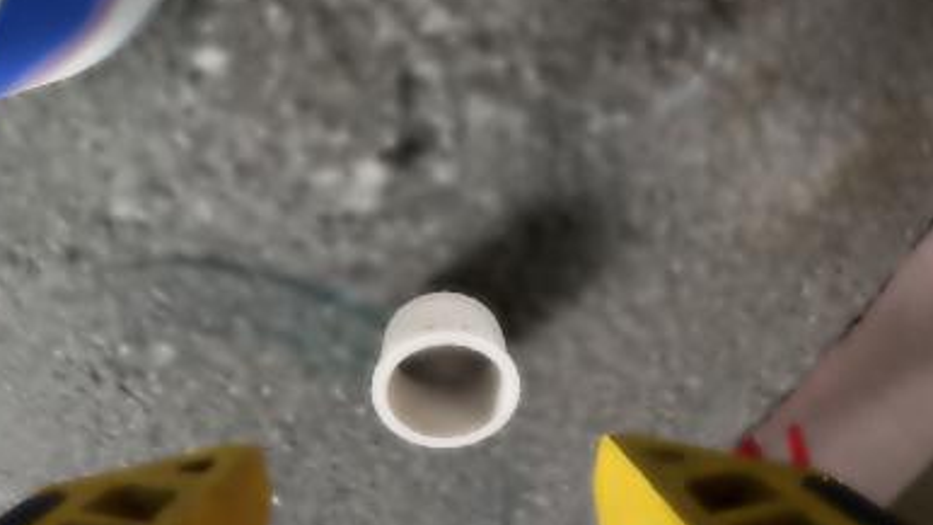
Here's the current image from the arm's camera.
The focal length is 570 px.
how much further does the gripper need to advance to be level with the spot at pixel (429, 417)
32 mm.

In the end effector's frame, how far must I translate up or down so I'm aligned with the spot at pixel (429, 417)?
17 mm down.

